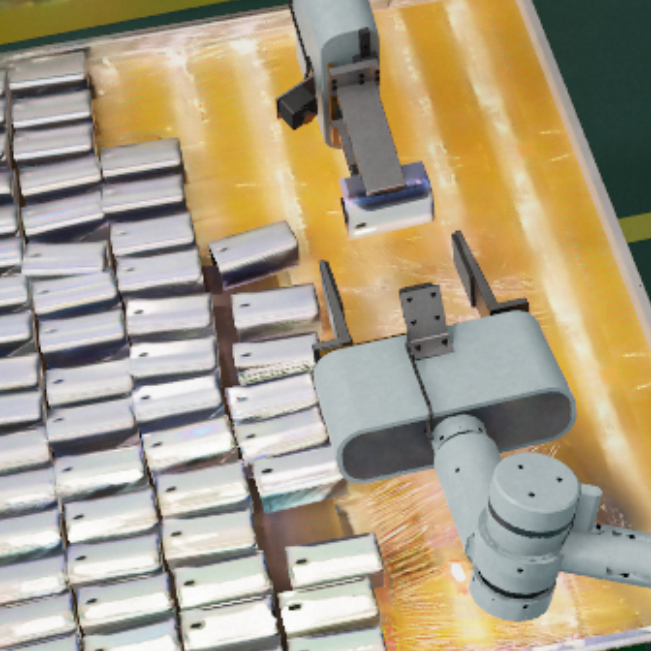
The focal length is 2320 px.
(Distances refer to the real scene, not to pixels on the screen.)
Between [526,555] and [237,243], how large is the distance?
1.702 ft

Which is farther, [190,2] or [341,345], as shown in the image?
[190,2]

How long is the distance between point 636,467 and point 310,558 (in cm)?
25.1

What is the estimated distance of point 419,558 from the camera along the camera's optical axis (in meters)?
1.646

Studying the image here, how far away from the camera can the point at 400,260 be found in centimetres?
182.1

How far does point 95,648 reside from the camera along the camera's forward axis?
1.581m

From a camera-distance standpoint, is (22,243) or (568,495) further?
(22,243)

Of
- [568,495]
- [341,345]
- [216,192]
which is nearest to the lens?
[568,495]

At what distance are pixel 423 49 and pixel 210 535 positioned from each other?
1.755 ft

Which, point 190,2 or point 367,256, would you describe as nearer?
point 367,256

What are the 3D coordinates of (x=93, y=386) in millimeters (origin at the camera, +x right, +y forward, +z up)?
(-171, 1719, -45)

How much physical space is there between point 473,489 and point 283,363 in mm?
315

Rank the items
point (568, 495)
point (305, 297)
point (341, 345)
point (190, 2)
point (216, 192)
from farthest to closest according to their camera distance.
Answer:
1. point (190, 2)
2. point (216, 192)
3. point (305, 297)
4. point (341, 345)
5. point (568, 495)

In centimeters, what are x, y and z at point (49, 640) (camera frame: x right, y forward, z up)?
(-18.8, 159.2, -21.4)

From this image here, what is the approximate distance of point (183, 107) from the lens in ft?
6.375

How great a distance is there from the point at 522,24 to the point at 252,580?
612 mm

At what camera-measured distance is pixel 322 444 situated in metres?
1.680

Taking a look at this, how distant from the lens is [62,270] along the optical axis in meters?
1.794

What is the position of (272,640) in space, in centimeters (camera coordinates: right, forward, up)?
(-3.6, 158.6, -21.4)

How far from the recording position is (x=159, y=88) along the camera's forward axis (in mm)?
1960

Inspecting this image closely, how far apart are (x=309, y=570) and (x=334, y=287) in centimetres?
19.5

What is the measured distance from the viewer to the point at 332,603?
1.589 metres

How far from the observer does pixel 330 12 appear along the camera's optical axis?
1.666 metres
